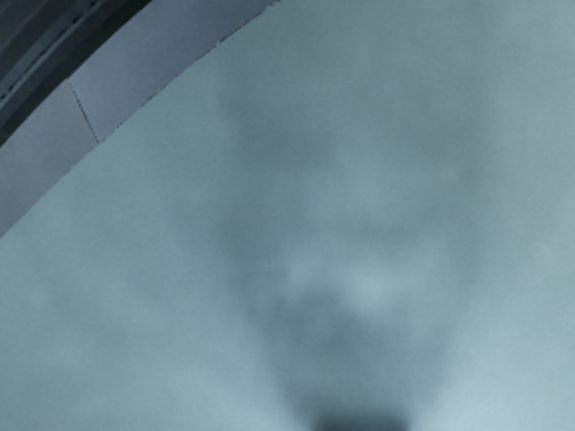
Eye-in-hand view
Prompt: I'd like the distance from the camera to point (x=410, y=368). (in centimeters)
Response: 9 cm.

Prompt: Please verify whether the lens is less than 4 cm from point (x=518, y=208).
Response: No.

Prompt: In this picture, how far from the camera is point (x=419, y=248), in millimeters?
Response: 80 mm.

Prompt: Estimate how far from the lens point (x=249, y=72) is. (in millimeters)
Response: 80 mm.

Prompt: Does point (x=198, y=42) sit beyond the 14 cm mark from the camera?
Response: No.

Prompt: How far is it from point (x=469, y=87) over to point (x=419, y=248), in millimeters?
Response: 30 mm.

